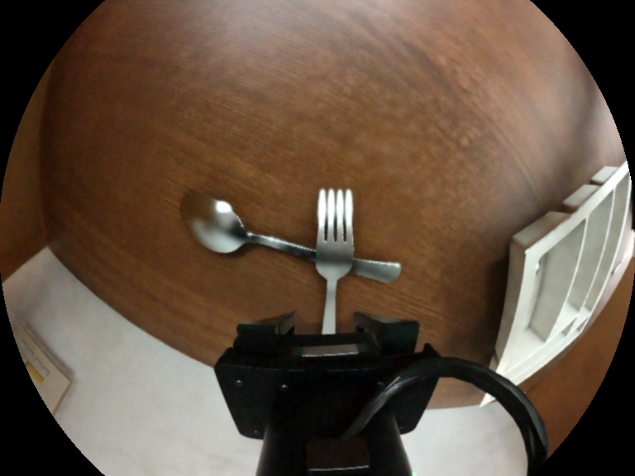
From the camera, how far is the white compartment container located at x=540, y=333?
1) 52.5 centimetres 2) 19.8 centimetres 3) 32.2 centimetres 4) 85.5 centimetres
2
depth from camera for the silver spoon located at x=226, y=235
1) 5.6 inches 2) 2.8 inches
1
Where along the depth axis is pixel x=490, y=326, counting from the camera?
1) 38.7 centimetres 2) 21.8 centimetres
2
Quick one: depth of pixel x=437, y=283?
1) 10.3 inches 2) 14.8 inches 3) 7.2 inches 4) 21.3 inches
3
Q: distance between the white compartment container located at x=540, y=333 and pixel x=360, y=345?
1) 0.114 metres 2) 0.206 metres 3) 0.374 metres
3
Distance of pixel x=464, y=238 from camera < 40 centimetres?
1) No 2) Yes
2
